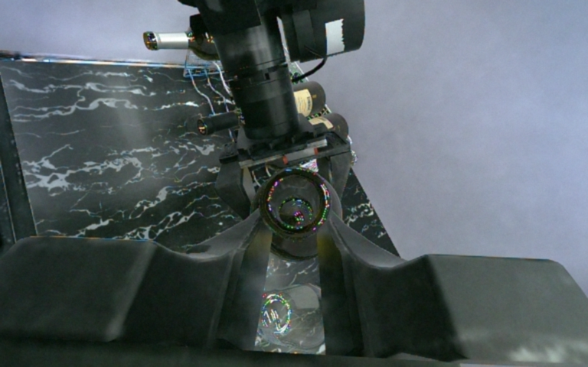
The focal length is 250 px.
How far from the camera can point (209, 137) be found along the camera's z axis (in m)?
0.58

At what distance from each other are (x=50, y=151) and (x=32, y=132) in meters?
0.04

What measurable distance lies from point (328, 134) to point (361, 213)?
0.51 metres

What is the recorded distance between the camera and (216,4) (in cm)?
15.1

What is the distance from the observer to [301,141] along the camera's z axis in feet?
0.72

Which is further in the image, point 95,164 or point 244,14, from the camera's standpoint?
point 95,164

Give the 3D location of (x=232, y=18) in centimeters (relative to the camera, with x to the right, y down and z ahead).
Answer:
(-3.9, -10.5, 16.0)

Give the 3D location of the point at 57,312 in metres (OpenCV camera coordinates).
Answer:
(-0.028, 0.015, 0.030)

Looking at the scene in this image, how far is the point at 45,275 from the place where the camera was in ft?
0.11

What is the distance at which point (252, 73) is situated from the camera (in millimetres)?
213

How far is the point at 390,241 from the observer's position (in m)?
0.73

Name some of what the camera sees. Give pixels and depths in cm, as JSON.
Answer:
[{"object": "dark wine bottle", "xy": [300, 215], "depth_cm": 35.8}]

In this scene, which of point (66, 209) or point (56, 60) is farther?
point (56, 60)

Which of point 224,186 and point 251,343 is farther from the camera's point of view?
point 224,186

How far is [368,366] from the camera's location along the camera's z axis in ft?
0.08

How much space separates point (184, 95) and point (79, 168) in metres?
0.27

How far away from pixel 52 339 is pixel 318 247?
11.7 cm

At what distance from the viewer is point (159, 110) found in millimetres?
550
